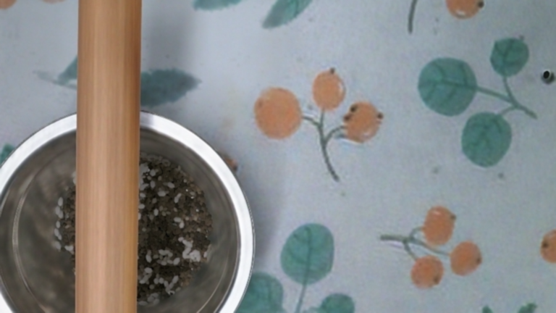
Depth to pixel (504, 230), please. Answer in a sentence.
The camera is 29.9 centimetres from pixel (504, 230).

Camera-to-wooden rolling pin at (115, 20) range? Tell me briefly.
Maybe 20.9 centimetres.

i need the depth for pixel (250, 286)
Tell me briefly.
Somewhere near 29.2 centimetres.

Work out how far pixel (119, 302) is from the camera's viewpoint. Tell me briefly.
Around 22.1 centimetres.

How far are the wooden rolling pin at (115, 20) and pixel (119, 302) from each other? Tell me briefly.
Around 12.2 centimetres, point to point.

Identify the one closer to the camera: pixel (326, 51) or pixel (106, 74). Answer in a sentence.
The nearer one is pixel (106, 74).

